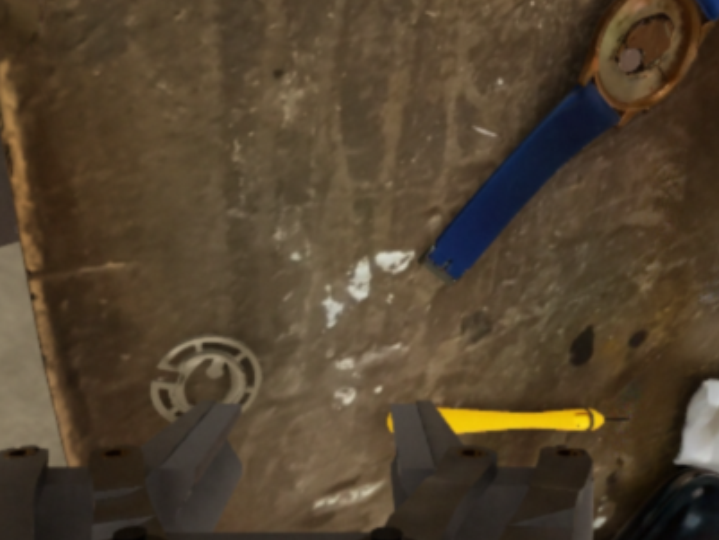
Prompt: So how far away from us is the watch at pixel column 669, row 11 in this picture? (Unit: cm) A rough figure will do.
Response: 21 cm.

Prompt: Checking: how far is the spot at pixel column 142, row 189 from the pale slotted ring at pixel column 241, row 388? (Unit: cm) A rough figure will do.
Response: 7 cm.

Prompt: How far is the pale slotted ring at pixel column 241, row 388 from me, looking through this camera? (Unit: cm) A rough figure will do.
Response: 22 cm.

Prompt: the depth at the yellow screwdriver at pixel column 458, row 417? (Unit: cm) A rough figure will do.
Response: 26 cm.

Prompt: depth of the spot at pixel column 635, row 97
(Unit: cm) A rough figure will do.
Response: 22 cm.

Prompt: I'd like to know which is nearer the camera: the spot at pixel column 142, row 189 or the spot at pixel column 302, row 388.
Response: The spot at pixel column 142, row 189.

